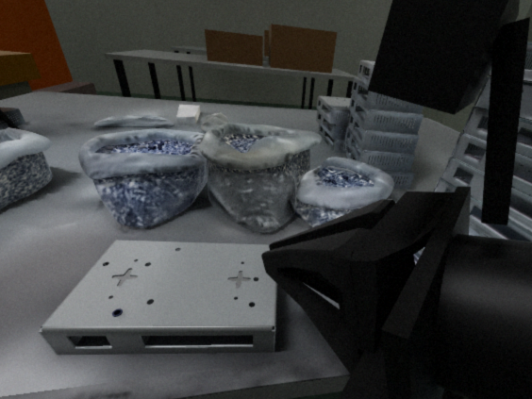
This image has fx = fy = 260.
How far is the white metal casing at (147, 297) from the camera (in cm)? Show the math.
Real size ≈ 13.6 cm
Endpoints: (66, 297), (277, 297)
Apparent size = 277 - 66 = 211 px
Distance from the camera = focal length × real size / apparent size = 260 × 13.6 / 211 = 16.8 cm
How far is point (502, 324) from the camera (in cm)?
7.0
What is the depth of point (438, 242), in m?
0.085
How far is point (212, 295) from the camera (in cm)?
17.7
